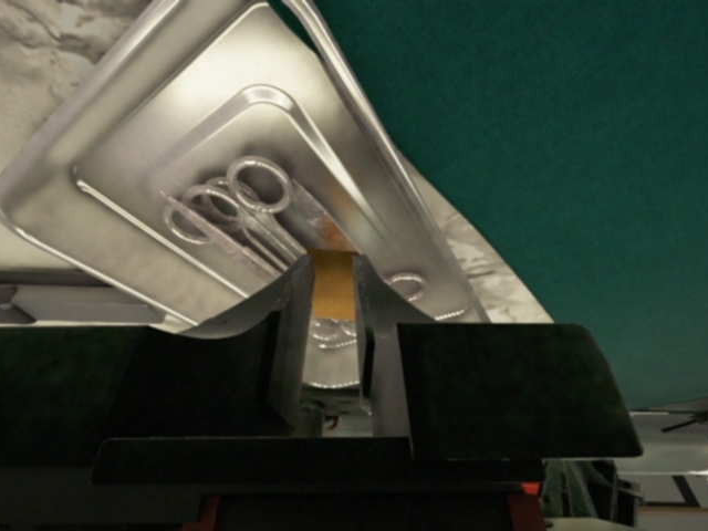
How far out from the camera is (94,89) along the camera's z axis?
0.286 ft

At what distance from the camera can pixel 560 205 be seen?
0.518ft

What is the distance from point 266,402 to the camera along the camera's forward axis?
0.07 metres

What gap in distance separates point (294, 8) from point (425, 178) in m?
0.09

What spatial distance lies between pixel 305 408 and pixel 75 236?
0.915 feet

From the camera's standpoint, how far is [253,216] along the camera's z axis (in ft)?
0.49

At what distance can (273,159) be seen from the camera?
5.42 inches

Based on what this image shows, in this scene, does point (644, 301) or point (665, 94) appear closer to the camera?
point (665, 94)

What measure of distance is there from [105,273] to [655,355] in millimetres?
416

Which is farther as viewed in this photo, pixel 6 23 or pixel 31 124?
pixel 31 124

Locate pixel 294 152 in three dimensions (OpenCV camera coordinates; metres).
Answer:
(-0.025, -0.048, 0.135)

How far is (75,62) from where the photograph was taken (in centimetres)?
11.2

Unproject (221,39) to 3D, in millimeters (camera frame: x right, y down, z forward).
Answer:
(-44, -75, 106)

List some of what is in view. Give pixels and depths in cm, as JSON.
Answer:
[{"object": "silver surgical instrument", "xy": [254, 219], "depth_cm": 15.0}]

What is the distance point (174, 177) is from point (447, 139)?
121 millimetres

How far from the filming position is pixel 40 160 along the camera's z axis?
10.7 cm

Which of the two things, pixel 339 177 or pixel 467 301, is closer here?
pixel 339 177

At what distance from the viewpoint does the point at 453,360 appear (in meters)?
0.03
